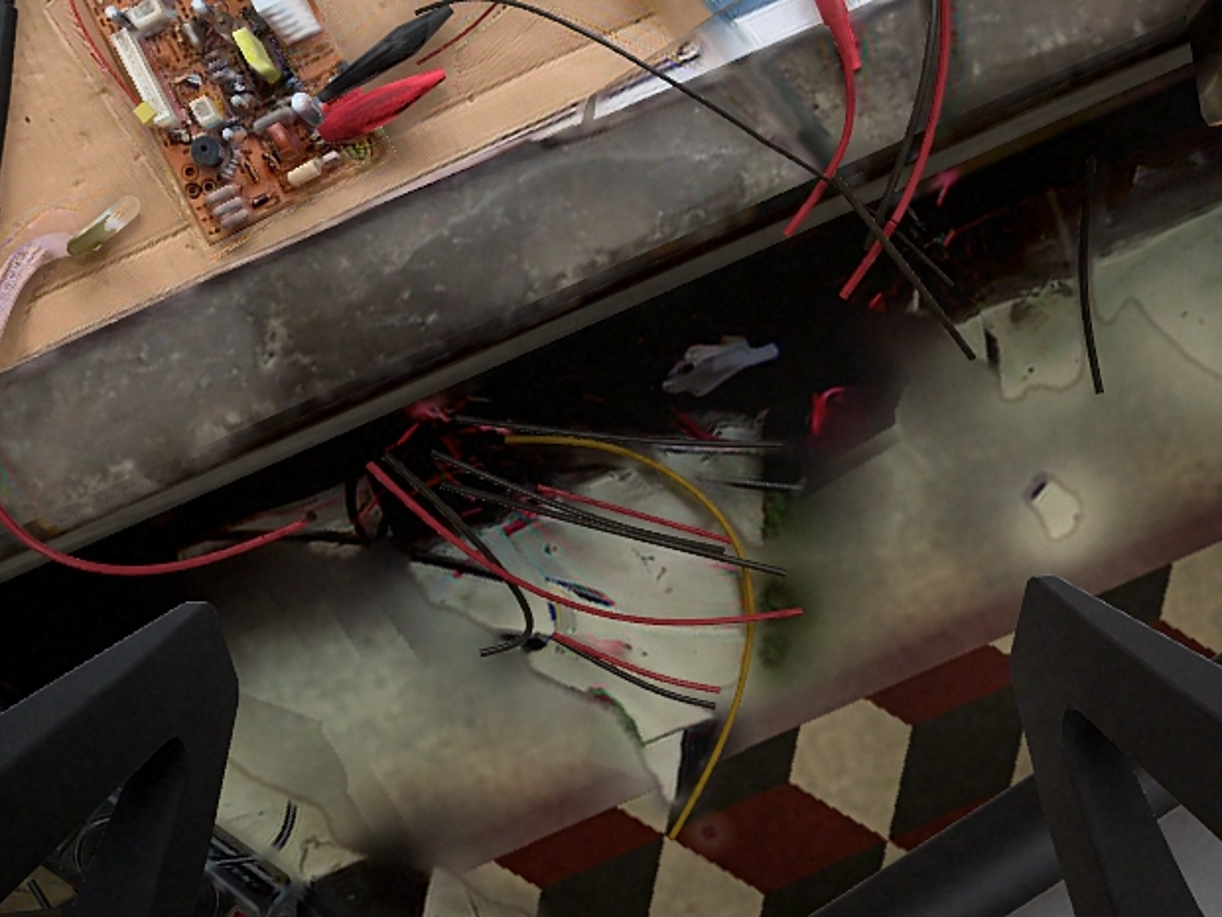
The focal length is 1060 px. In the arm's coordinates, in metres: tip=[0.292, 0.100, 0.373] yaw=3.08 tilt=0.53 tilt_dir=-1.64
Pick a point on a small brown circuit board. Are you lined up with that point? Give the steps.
Small brown circuit board: at (243, 115)
Where the gripper would land: (622, 452)
Gap right in the picture ≈ -0.141 m
Gap up in the picture ≈ 0.140 m
Picture right, in the arm's axes = (cos(yaw), sin(yaw)) = (cos(3.08), sin(3.08)) = (-0.998, 0.062)
Picture up, in the arm's axes = (-sin(yaw), cos(yaw)) = (-0.062, -0.998)
Move = gap right × picture right + gap up × picture up = -0.141 × (-0.998, 0.062) + 0.140 × (-0.062, -0.998) = (0.132, -0.148) m
Goal = tip + move = (0.292, 0.100) + (0.132, -0.148) = (0.424, -0.048) m
Distance to move = √(0.132² + (-0.148)²) = 0.198 m
Lined up (within 0.02 m)? 0.198 ≥ 0.02, so no
